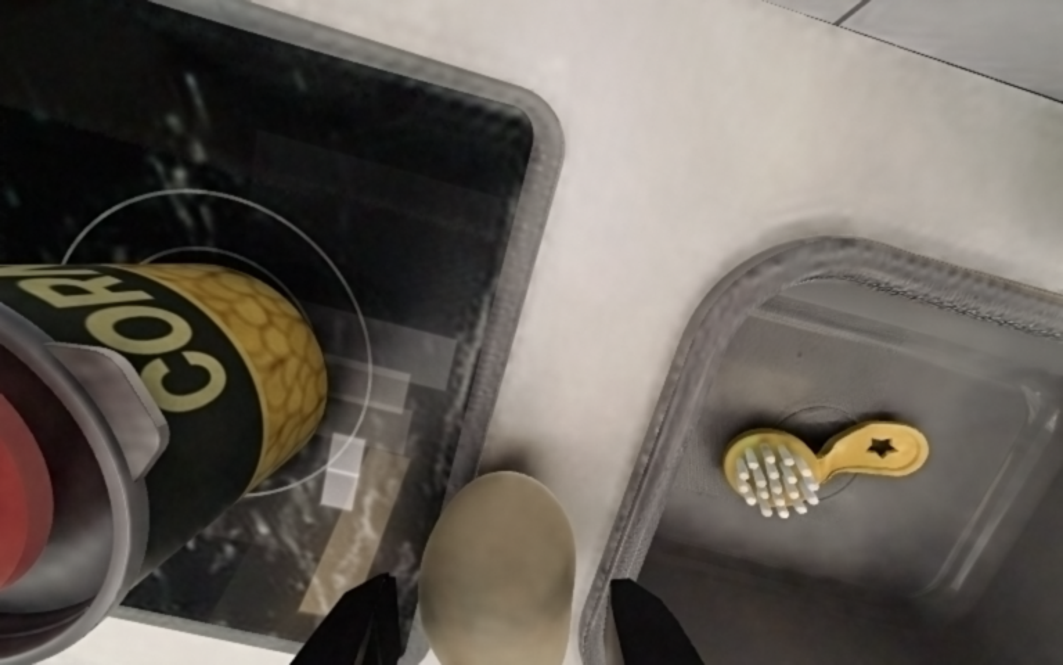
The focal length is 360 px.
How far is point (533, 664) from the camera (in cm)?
8.6
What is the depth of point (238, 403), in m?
0.07
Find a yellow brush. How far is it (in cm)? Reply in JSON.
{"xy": [773, 477], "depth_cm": 16.2}
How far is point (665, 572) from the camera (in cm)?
18.8
